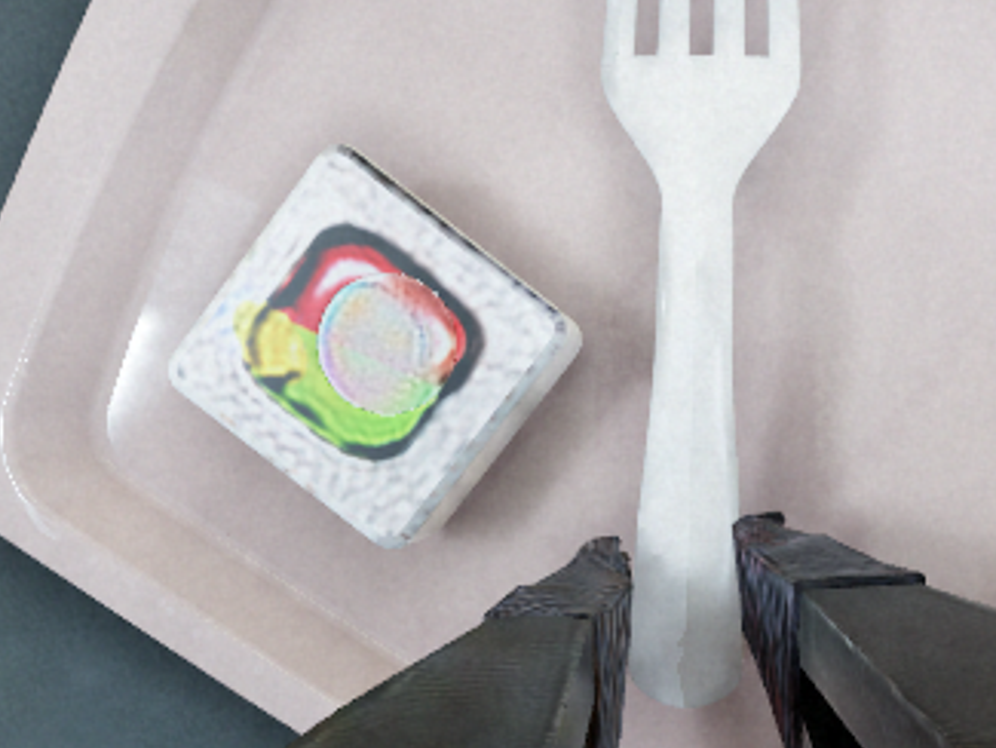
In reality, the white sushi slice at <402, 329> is 3.9 cm wide.
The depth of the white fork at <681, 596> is 14.8 cm.
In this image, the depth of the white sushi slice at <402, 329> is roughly 15.2 cm.
